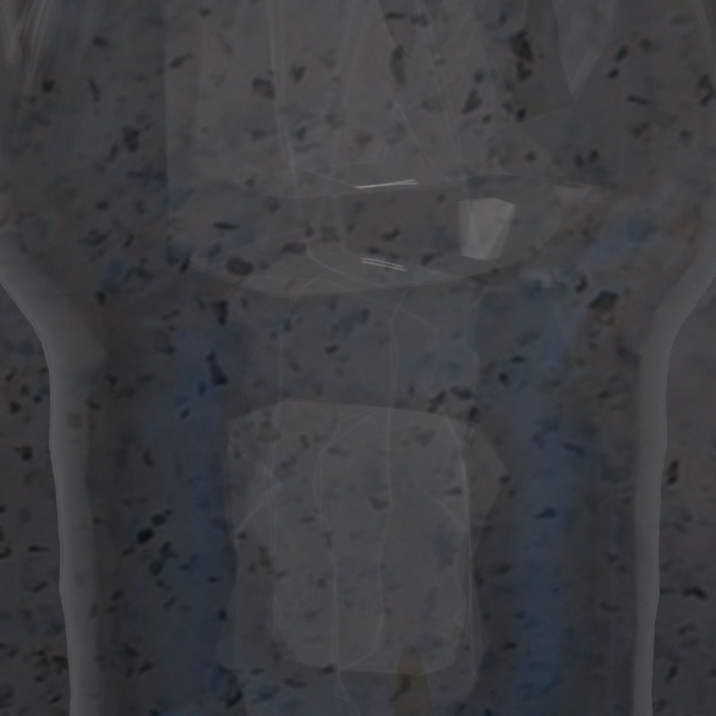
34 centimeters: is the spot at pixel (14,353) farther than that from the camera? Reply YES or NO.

NO.

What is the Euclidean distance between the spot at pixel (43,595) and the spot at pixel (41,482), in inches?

approx 0.7 inches

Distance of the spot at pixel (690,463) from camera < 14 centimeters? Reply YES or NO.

NO.

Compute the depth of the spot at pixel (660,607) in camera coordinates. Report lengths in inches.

8.4 inches, roughly.

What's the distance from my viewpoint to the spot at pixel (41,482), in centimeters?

Maybe 20.7 centimeters.

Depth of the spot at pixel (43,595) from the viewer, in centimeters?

Close to 21.2 centimeters.

